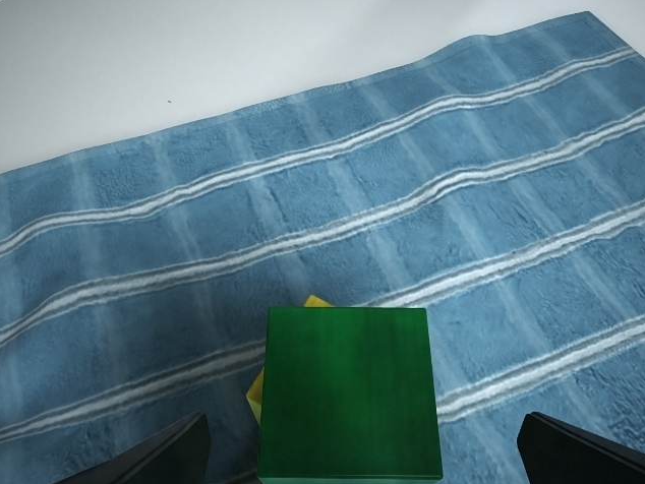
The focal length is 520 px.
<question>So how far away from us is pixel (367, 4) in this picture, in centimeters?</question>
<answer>about 42cm</answer>
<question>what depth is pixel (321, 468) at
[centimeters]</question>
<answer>about 14cm</answer>
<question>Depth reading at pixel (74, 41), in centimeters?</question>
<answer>about 40cm</answer>
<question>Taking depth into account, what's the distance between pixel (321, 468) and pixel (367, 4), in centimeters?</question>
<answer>about 38cm</answer>
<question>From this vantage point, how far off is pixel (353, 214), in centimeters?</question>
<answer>about 31cm</answer>
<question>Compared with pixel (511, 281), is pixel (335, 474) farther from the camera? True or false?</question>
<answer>false</answer>
